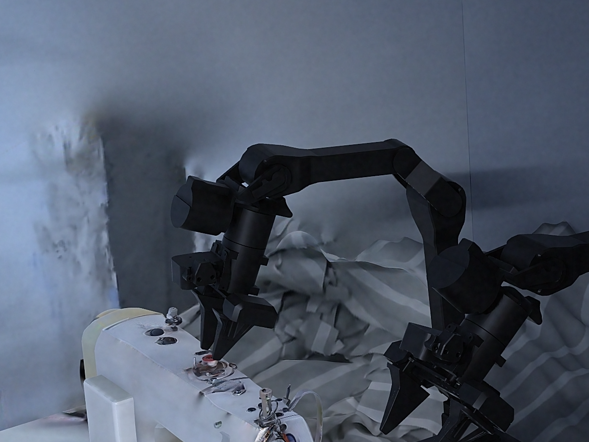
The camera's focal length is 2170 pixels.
Depth of the spot at pixel <533, 85> minus depth of the spot at pixel <457, 416>? No need to be exact.
Answer:
1.3 meters.
Depth of the spot at pixel <583, 72> minus depth of the spot at pixel <536, 276>? No need to be exact.
Answer:
1.3 meters.
Depth of the spot at pixel <373, 405> minus depth of the spot at pixel <258, 313>? No need to be exact.
Answer:
0.6 meters.
I need the actual distance from the spot at pixel <258, 313> to the spot at pixel <533, 85>, not the on-screen one. No need to be exact.
Answer:
1.1 meters.
Estimate the camera's range to the spot at pixel <374, 356>. No need to be exact.
Answer:
3.4 meters.
